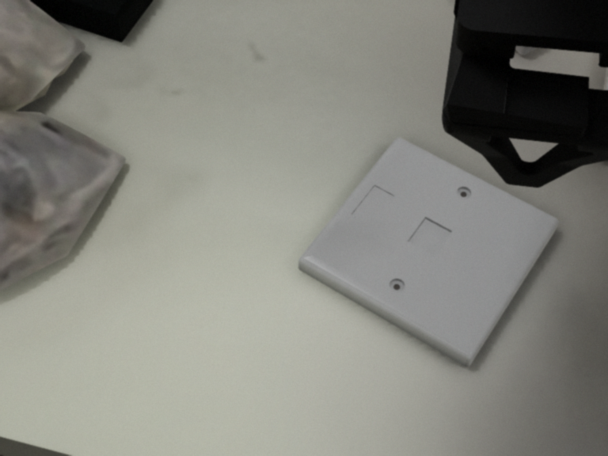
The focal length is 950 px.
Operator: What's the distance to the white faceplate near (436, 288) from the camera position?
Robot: 41.9 centimeters
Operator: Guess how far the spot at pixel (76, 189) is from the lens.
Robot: 44.4 centimeters
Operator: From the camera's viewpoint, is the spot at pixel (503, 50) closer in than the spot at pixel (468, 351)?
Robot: yes
